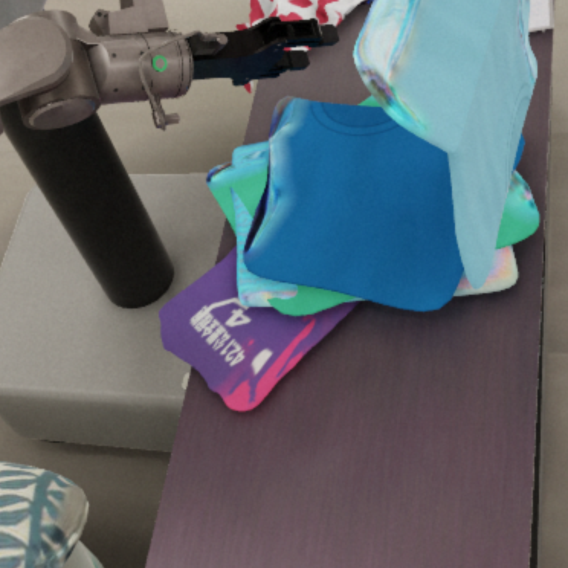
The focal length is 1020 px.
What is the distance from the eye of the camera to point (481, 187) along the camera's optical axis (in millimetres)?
1067

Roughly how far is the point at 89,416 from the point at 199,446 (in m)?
0.587

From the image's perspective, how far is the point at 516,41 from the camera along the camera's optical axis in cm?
114.4

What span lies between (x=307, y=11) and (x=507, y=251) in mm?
531

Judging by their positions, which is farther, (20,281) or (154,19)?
(20,281)

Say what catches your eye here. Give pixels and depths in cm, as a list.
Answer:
- folded pale blue shirt [475,77]: 97.3 cm
- folded green shirt [251,179]: 134.5 cm

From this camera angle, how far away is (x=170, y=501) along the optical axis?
1.152 metres

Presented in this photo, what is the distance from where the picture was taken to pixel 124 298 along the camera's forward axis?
171.5cm

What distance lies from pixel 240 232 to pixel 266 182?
8.1 cm

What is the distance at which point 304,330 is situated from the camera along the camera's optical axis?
122.8cm

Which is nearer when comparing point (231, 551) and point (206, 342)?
point (231, 551)

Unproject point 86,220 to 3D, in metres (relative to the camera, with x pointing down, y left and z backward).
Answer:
(-0.096, 0.299, -1.532)

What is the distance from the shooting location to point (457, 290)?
120.2cm

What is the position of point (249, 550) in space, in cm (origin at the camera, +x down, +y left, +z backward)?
(28.7, 3.7, -110.3)

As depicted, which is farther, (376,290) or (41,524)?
(41,524)

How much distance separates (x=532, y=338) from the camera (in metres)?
1.178

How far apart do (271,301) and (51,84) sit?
1.678ft

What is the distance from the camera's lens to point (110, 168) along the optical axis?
1.497m
